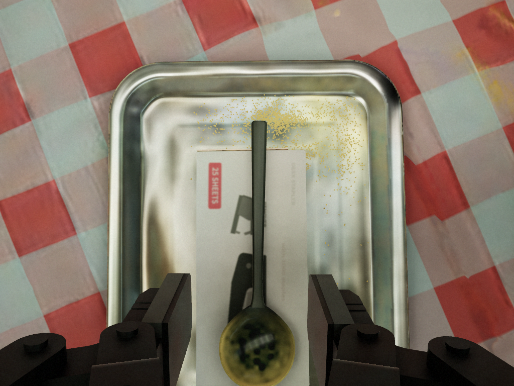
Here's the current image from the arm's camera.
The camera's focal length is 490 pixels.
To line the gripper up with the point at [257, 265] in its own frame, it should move 0.1 in right and 0.8 in down.
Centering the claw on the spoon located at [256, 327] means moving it 0.1 in right and 2.1 in down.
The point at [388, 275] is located 6.6 in from the end effector's fingertips.
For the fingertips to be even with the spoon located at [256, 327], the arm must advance 3.7 in.
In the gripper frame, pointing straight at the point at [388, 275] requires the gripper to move down.
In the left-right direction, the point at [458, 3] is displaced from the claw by 5.3 in right.
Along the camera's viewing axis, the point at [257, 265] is 9.9 in out.
